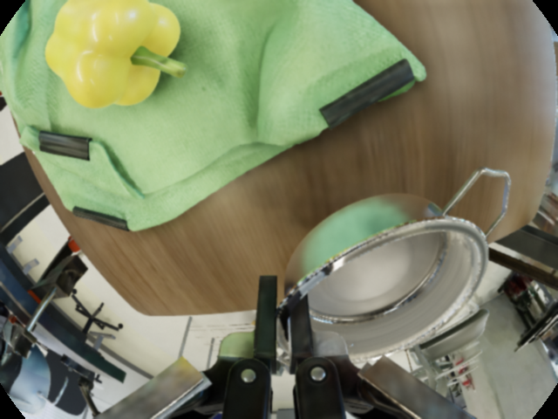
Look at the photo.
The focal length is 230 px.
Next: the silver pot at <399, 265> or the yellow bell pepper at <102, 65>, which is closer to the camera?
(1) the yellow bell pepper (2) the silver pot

1

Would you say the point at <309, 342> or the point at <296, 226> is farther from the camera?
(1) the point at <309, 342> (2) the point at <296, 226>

2

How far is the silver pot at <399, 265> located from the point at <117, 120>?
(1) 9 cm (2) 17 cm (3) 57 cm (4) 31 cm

2

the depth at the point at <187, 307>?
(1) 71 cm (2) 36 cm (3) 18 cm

3

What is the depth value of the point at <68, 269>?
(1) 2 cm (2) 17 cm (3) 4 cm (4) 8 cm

2

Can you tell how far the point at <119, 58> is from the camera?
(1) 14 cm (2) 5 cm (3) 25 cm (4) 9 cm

2

